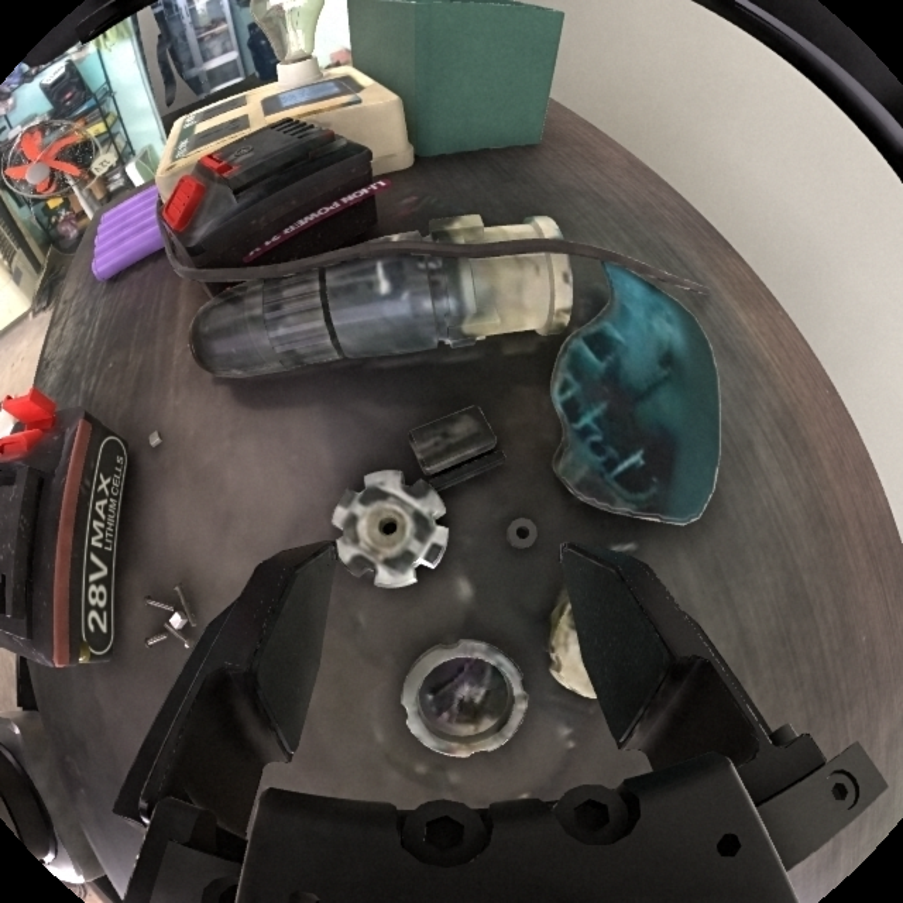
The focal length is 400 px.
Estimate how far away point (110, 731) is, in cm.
10.0
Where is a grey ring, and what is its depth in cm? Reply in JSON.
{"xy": [479, 714], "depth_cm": 11.8}
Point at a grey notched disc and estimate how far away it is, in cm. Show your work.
Pixel: (360, 543)
Endpoints: (377, 471), (404, 585)
Apparent size = sqrt((404 - 377)^2 + (585 - 471)^2) = 117 px
Actual size ≈ 4.2 cm
Depth = focal length * actual size / apparent size = 400 * 4.2 / 117 = 14.4 cm
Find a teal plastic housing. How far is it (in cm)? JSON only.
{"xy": [615, 440], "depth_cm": 14.0}
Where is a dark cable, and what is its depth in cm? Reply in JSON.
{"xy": [559, 247], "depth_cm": 12.0}
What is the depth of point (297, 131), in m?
0.145
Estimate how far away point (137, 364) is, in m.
0.169
